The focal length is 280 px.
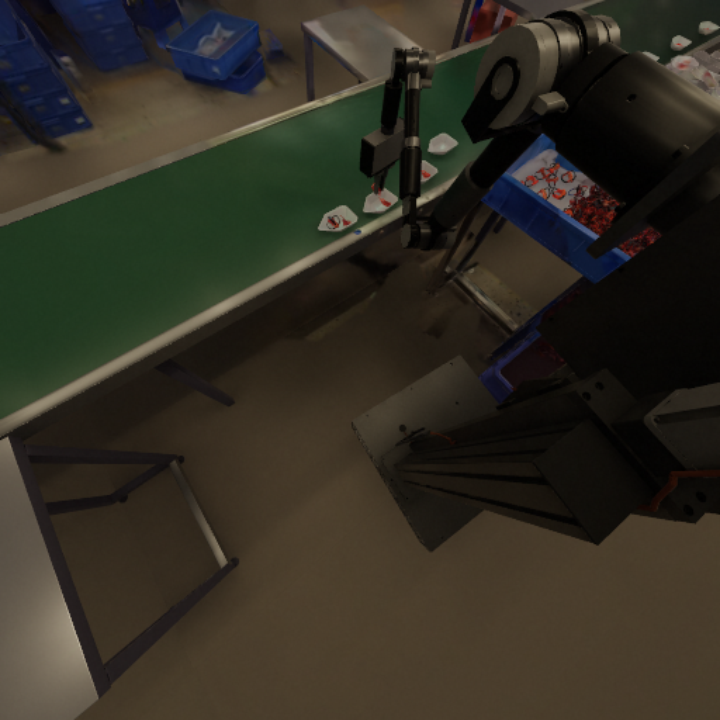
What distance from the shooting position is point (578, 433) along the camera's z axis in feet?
0.900

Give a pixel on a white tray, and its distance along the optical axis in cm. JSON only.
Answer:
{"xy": [371, 207], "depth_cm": 95.7}

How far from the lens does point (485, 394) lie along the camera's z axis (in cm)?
111.5

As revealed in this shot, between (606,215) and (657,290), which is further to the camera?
(606,215)

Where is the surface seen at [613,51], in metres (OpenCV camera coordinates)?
(0.261, -0.317, 0.285)

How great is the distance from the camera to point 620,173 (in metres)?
0.294

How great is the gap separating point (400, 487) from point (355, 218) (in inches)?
36.28

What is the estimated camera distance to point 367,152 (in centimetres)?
73.4

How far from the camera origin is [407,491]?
956 millimetres

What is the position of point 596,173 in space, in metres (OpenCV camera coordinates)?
(0.270, -0.212, 0.315)

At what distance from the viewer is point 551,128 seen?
0.334 m

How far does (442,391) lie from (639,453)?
0.856m

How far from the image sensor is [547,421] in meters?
0.333

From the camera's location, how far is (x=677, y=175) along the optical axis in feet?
0.790

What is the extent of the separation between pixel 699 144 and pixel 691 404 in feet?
0.736

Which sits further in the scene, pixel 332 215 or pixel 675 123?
pixel 332 215

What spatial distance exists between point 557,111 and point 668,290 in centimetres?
23.4

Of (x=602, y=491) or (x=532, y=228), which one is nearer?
(x=602, y=491)
